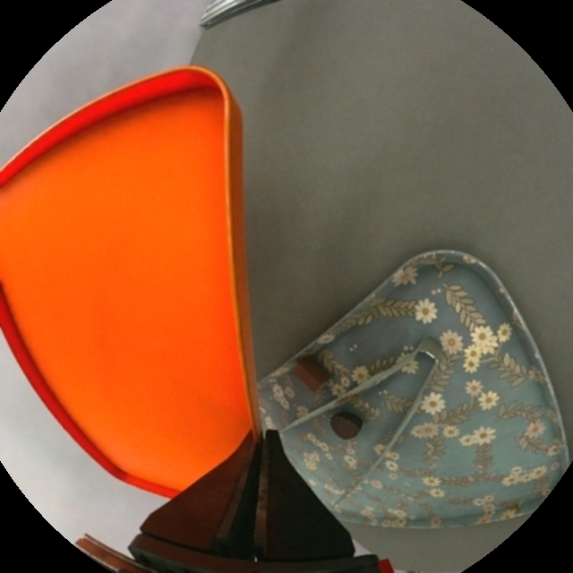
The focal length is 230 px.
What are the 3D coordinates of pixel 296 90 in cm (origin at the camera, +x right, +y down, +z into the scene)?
(1.0, -19.8, 17.5)

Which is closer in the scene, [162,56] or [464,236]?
[464,236]

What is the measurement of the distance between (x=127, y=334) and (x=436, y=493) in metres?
0.308

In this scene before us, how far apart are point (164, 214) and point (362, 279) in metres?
0.154

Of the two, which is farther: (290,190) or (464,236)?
(290,190)

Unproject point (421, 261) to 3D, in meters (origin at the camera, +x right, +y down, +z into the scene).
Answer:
(0.085, -0.016, 0.128)

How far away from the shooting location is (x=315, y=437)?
0.253 meters

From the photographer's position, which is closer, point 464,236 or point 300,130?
point 464,236

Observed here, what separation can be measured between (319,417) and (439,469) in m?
0.151

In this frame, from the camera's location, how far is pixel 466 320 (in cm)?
12.0

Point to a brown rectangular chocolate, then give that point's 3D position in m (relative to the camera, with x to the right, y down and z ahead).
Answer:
(311,378), at (0.024, 0.090, 0.215)

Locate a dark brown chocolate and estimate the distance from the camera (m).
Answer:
(338, 422), 0.200 m

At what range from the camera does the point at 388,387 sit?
0.171 meters

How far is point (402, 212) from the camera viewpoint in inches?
5.68

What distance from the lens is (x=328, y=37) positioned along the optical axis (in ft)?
0.422

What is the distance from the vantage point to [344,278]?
0.192 m

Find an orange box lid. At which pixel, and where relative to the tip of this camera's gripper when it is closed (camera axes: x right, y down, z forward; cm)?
[142,269], offset (-4.1, -9.1, -2.9)

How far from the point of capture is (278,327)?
0.881 feet

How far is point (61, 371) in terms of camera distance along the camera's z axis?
101mm

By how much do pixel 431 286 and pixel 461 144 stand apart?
0.331 feet
